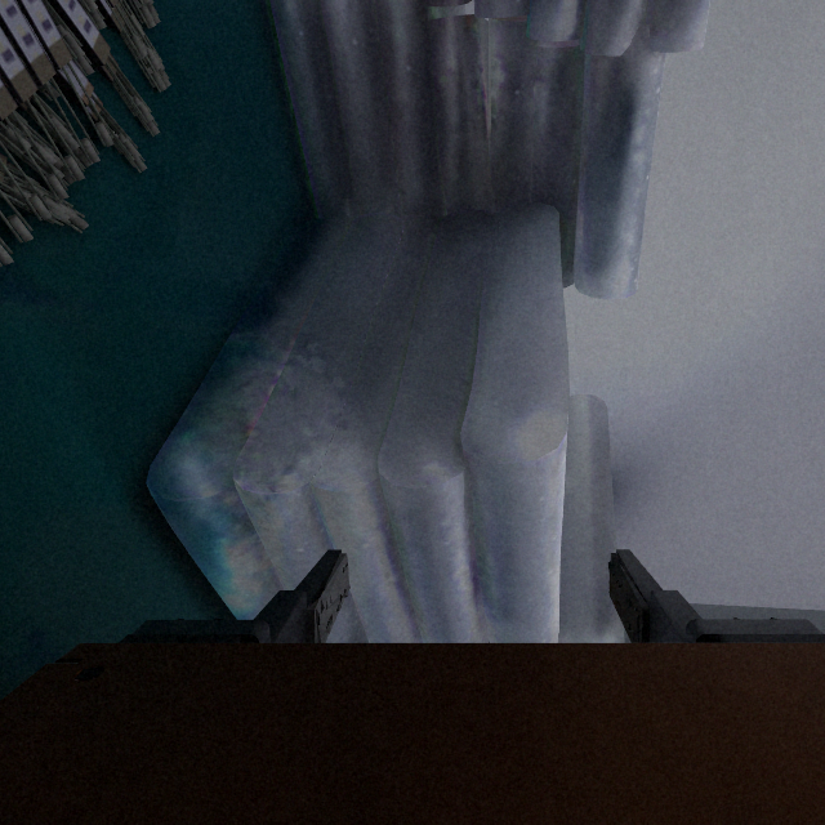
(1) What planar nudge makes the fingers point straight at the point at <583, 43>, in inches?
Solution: Right by 2.8 inches / up by 10.7 inches
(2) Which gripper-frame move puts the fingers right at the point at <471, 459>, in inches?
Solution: Left by 0.2 inches / up by 0.7 inches / forward by 3.4 inches
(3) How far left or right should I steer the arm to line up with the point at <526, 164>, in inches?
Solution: Right by 1.5 inches
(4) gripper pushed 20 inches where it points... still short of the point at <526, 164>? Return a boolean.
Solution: False
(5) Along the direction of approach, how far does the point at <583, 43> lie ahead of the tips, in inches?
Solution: Approximately 10.4 inches
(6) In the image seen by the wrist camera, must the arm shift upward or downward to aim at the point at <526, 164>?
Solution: Up
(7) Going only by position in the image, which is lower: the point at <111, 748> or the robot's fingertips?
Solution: The point at <111, 748>
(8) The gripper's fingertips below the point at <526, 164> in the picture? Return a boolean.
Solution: True
